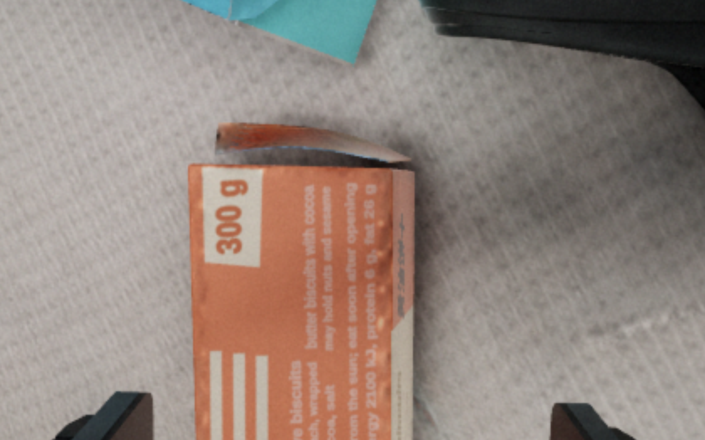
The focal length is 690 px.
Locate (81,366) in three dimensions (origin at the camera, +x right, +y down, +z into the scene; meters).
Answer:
(-0.136, 0.074, 0.353)

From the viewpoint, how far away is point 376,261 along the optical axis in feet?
0.863

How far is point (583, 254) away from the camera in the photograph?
29.0 cm

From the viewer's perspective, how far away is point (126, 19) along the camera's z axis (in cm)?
32.8

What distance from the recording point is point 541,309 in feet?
0.974

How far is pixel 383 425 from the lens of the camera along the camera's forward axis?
0.885ft

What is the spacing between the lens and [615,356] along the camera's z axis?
29.2cm

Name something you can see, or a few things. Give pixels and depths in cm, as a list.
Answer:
- orange snack box [281,252]: 27.1 cm

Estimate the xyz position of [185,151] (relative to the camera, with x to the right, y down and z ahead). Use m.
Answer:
(-0.078, -0.032, 0.328)

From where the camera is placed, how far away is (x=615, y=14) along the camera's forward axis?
19.6 cm

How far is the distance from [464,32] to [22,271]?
258mm

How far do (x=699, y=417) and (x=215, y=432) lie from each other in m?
0.200

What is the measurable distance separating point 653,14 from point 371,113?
136 mm

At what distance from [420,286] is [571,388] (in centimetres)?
7.8

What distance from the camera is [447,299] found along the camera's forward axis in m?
0.306

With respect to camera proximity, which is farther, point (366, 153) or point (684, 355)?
point (684, 355)

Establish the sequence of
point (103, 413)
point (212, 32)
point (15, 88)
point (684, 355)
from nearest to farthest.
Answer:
1. point (103, 413)
2. point (684, 355)
3. point (212, 32)
4. point (15, 88)

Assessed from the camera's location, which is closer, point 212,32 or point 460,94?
point 460,94
